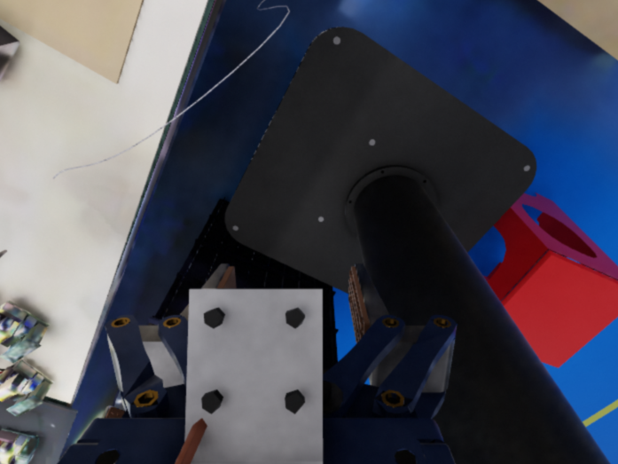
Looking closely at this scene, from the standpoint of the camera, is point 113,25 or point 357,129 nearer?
point 113,25

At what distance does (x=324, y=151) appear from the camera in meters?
0.703

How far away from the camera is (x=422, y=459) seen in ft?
0.239

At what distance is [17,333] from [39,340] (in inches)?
0.90

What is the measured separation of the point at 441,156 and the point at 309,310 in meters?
0.704

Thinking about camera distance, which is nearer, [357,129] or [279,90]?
[357,129]

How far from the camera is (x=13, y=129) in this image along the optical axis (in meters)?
0.322

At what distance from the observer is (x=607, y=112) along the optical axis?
3.327 ft

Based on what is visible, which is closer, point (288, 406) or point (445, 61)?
point (288, 406)

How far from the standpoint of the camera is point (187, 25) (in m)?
0.279

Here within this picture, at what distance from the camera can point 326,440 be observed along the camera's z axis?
77 mm

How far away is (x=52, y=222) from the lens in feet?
1.210

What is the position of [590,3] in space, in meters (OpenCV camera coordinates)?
(0.436, -0.354, 0.543)

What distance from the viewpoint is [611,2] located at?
0.530 m

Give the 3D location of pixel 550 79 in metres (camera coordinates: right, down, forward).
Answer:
(0.667, -0.422, 0.974)

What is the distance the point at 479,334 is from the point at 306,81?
1.650ft

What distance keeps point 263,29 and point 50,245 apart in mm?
782

